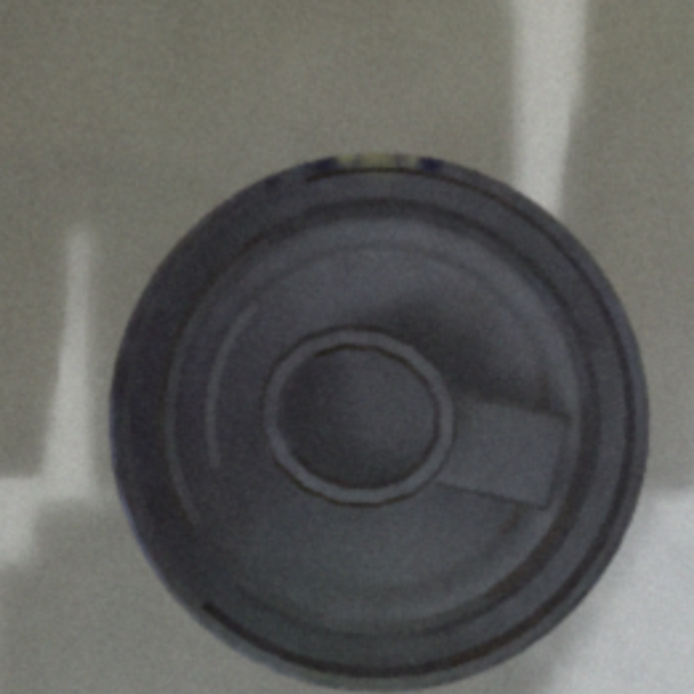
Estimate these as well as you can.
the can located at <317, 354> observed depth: 168 millimetres
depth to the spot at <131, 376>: 168 millimetres
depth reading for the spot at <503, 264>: 169 millimetres
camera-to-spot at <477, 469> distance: 169 millimetres
